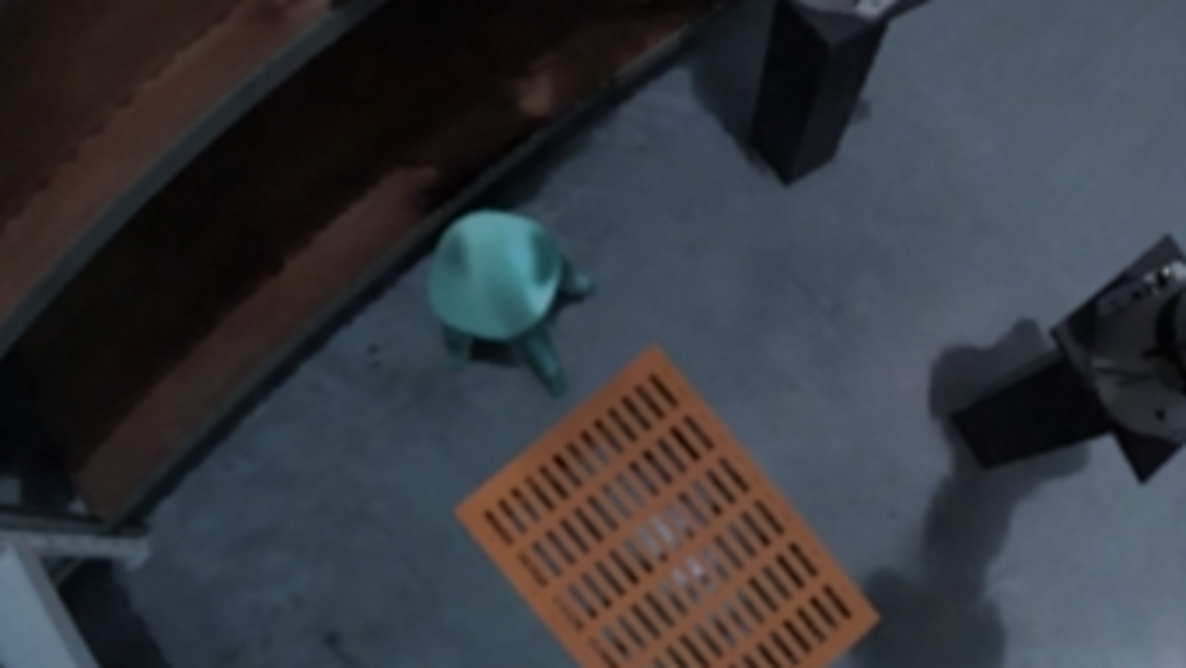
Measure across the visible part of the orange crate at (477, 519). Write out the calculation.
Actual size ≈ 33.2 cm
Edge pixels: (566, 649), (769, 481)
Size in the image = sqrt((769 - 566)^2 + (649 - 481)^2) = 264 px
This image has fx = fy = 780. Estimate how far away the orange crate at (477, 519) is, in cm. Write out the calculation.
Depth = focal length * actual size / size in the image = 780 * 33.2 / 264 = 98.1 cm
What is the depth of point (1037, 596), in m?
1.148
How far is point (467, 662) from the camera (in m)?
1.249
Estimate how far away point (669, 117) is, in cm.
134.4
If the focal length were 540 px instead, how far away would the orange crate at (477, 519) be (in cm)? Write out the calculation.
Depth = focal length * actual size / size in the image = 540 * 33.2 / 264 = 67.9 cm
